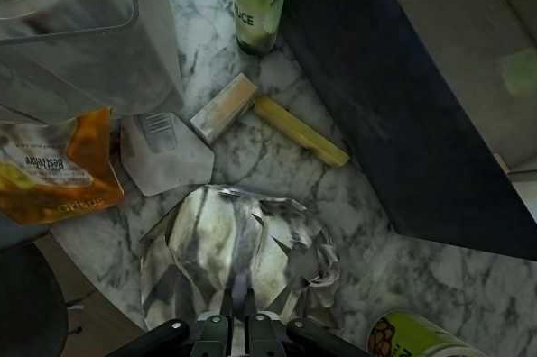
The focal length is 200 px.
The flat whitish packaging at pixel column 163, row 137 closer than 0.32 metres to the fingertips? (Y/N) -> Y
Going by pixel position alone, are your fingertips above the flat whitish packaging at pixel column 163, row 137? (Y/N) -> N
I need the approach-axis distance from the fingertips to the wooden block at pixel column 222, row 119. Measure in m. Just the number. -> 0.057
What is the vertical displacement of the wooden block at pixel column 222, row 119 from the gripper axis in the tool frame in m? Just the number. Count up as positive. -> 0.159
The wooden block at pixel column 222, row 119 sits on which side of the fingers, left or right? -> left
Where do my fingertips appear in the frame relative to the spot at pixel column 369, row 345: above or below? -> above
